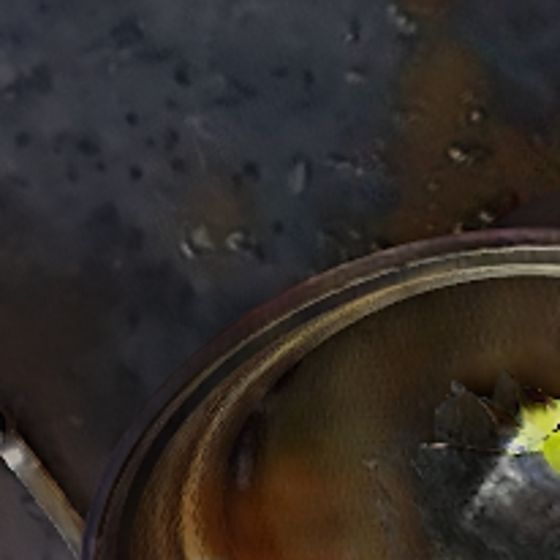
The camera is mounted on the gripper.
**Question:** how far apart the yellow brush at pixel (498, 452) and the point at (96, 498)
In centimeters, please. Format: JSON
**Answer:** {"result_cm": 9.7}

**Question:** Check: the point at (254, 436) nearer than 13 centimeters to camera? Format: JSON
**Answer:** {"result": false}

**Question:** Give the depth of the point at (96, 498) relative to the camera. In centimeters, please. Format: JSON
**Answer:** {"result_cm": 17.7}

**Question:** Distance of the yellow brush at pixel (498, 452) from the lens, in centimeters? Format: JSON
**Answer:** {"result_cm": 19.8}

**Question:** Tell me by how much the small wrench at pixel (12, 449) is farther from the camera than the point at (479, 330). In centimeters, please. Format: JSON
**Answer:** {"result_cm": 4.4}

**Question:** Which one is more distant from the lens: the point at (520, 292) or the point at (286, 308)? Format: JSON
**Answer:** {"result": "point at (520, 292)"}

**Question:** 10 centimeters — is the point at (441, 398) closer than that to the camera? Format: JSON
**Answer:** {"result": false}

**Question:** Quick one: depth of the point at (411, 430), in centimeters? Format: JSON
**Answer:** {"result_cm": 21.8}

